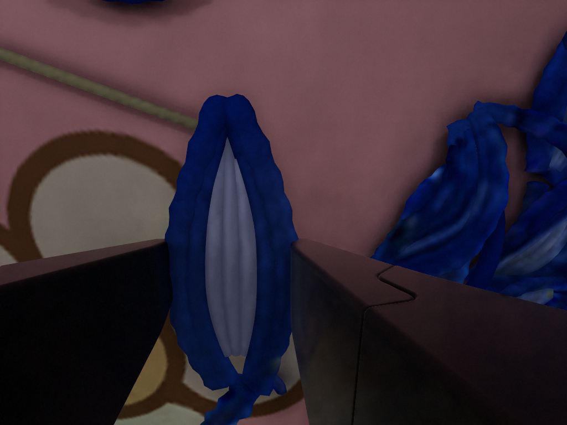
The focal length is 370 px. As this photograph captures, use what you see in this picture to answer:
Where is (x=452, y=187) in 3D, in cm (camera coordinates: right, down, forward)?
(5.0, -0.7, 11.0)

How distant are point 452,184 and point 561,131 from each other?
0.029 meters

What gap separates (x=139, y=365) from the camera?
2.55 inches

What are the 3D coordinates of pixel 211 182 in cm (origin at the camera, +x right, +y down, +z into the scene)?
(-1.4, -0.6, 7.2)

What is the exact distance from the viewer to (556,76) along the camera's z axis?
4.18 inches

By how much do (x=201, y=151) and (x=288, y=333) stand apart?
0.146 feet

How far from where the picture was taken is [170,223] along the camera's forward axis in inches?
2.97

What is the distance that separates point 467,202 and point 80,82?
120 mm

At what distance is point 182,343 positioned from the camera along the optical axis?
0.279 feet

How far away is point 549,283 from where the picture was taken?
0.381ft

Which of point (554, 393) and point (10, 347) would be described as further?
point (10, 347)

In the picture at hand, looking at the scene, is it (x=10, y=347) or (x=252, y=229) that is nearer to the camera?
(x=10, y=347)

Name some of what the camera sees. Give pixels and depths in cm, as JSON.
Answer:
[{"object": "blue petal", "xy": [241, 236], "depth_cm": 7.6}, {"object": "thin stick", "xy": [14, 60], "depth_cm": 10.8}]

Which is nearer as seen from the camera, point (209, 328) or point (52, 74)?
point (209, 328)

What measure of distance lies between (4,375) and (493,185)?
0.114 metres

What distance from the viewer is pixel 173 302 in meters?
0.081

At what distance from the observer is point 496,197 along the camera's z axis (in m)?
0.105

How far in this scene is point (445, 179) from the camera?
111 millimetres
